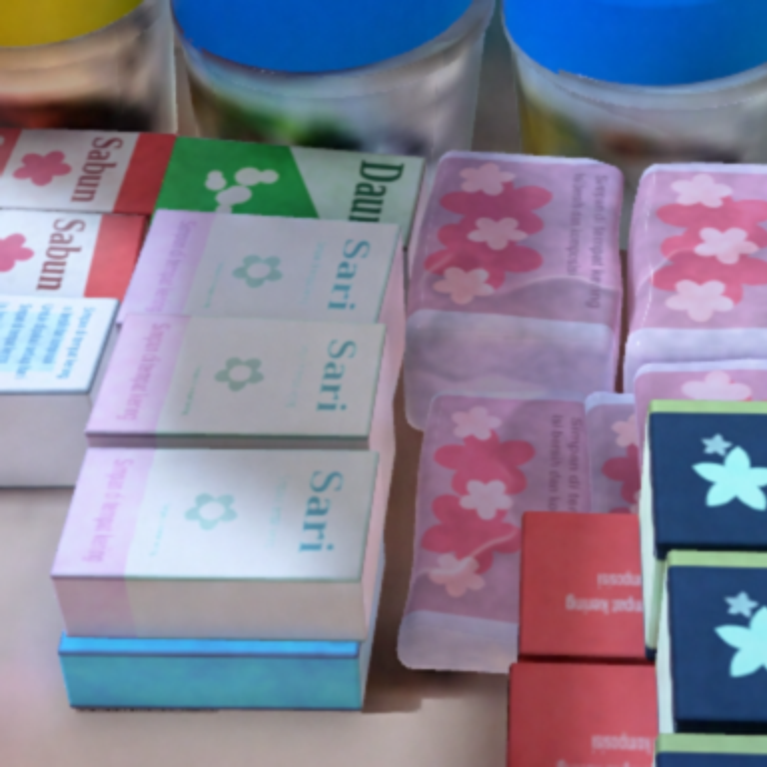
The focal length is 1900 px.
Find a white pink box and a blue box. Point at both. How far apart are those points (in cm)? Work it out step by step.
White pink box: at (136, 516), depth ≈ 51.9 cm
Blue box: at (94, 660), depth ≈ 52.0 cm
Gap across the image ≈ 4.1 cm
Depth gap = 52.0 - 51.9 = 0.1 cm
Straight-line distance = sqrt(gap across the image^2 + depth gap^2) = sqrt(4.1^2 + 0.1^2) = 4.1 cm
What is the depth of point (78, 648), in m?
0.519
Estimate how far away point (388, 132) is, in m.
0.661
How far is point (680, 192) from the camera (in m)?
0.644
